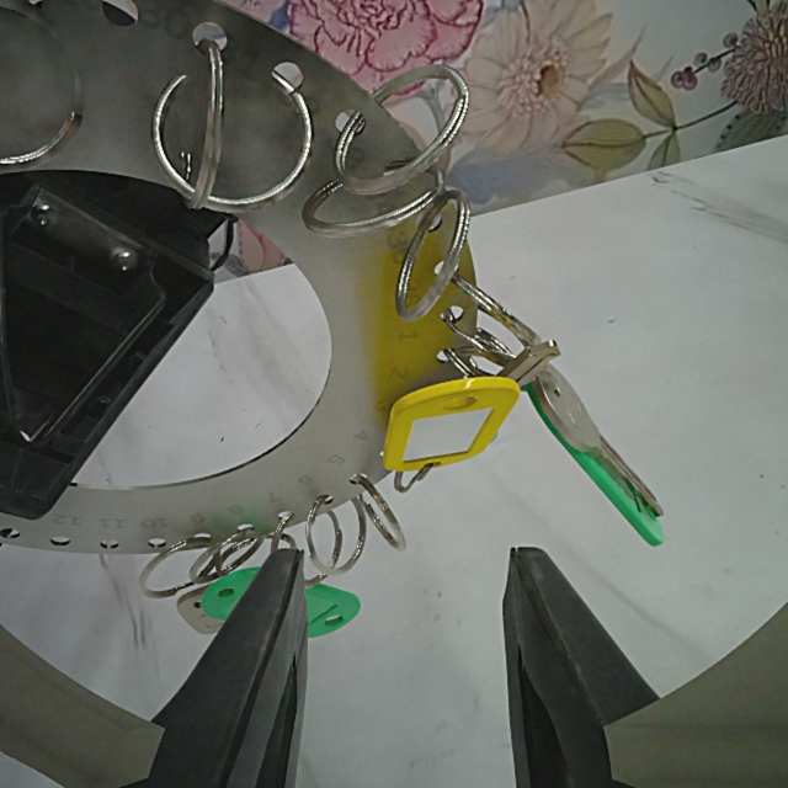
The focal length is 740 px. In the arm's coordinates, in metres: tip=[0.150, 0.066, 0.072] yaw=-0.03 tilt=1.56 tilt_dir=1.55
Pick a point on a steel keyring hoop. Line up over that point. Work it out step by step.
Steel keyring hoop: at (390, 304)
Spot straight below the gripper: below the picture
Gap right in the picture ~ 0.005 m
Gap up in the picture ~ 0.042 m
Picture right, in the arm's axes = (cos(yaw), sin(yaw)) = (cos(-0.03), sin(-0.03)) = (1.000, -0.030)
Picture up, in the arm's axes = (-sin(yaw), cos(yaw)) = (0.030, 1.000)
Move = gap right * picture right + gap up * picture up = 0.005 * (1.000, -0.030) + 0.042 * (0.030, 1.000) = (0.006, 0.042) m
Target = tip + move = (0.150, 0.066) + (0.006, 0.042) = (0.156, 0.108) m
Distance to move = sqrt(0.006**2 + 0.042**2) = 0.042 m
Lined up already (within 0.02 m)? 0.042 >= 0.02, so no
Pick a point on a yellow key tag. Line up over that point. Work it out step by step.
Yellow key tag: at (426, 414)
Spot straight below the gripper: below the picture
Gap right in the picture ~ 0.007 m
Gap up in the picture ~ 0.026 m
Picture right, in the arm's axes = (cos(yaw), sin(yaw)) = (cos(-0.03), sin(-0.03)) = (1.000, -0.030)
Picture up, in the arm's axes = (-sin(yaw), cos(yaw)) = (0.030, 1.000)
Move = gap right * picture right + gap up * picture up = 0.007 * (1.000, -0.030) + 0.026 * (0.030, 1.000) = (0.008, 0.026) m
Target = tip + move = (0.150, 0.066) + (0.008, 0.026) = (0.158, 0.092) m
Distance to move = sqrt(0.008**2 + 0.026**2) = 0.027 m
Lined up already (within 0.02 m)? 0.027 >= 0.02, so no
